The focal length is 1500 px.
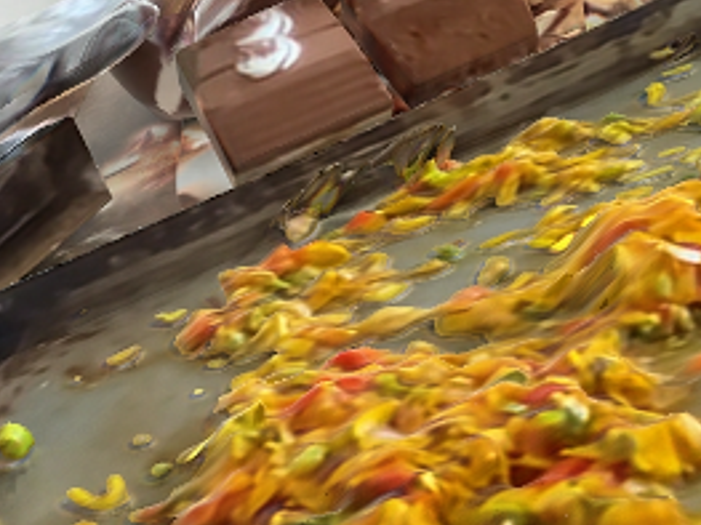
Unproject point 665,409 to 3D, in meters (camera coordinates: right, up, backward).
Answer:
(0.081, -0.038, -0.387)

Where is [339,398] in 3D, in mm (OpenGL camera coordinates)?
(-3, -39, -430)

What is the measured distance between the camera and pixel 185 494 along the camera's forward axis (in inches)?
17.21

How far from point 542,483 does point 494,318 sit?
0.125m

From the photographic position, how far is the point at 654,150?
0.571 m

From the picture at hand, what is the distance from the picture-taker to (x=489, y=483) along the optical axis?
367 millimetres

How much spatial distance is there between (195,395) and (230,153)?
157mm

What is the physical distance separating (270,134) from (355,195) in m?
0.045

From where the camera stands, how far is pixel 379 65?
69.3 centimetres

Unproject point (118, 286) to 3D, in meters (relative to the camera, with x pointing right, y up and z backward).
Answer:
(-0.101, -0.010, -0.649)

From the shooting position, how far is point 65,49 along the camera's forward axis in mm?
812

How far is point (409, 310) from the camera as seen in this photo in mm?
512

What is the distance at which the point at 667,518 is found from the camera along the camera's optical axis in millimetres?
332

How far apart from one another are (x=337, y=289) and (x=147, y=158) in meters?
0.393

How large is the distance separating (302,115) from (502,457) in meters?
0.306

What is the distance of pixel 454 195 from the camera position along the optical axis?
59.8 cm

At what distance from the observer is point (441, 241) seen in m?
0.570
